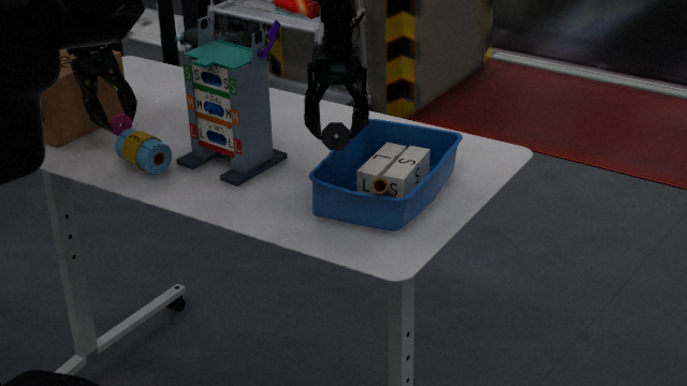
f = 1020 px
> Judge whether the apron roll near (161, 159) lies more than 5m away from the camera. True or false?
False.
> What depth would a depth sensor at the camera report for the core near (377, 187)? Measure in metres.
1.89
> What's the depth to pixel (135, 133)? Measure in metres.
2.15
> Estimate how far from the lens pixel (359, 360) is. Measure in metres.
2.84
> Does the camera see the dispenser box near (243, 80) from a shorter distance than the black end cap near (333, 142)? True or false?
False.
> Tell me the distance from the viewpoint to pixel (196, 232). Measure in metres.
3.49
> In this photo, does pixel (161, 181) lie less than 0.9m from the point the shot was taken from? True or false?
False.
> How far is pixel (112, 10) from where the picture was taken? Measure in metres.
1.45
